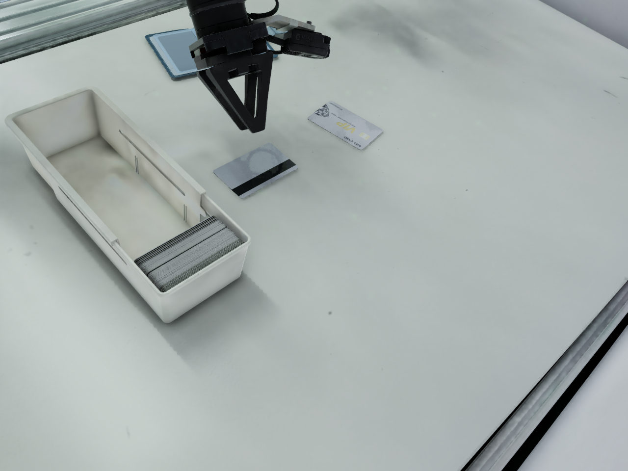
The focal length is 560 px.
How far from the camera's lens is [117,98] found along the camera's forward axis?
69.0cm

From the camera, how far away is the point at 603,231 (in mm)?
652

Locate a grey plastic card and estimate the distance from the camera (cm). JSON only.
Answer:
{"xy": [266, 167], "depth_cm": 64.5}

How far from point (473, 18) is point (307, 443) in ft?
2.530

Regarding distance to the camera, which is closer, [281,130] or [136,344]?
[136,344]

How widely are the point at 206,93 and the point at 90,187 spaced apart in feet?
0.686

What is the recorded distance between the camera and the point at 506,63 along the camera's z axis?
0.859 meters

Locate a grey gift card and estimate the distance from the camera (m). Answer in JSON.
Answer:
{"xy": [350, 124], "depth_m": 0.714}

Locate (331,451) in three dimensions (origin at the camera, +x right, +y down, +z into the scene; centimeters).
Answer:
(1.4, 17.5, 44.9)

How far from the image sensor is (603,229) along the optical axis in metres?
0.653

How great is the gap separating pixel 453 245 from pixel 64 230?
0.405m

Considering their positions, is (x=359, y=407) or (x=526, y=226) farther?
(x=526, y=226)

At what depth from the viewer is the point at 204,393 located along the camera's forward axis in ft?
1.530

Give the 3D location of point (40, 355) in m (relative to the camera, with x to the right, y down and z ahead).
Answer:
(-0.230, 0.101, 0.469)

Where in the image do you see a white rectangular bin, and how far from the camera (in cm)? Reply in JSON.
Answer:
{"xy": [98, 186], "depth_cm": 59.0}

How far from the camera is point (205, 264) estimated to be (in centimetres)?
48.1

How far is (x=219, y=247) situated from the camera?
0.495m

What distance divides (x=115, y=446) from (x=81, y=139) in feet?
1.153

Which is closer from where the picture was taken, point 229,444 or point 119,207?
point 229,444

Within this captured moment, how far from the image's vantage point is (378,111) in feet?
2.431
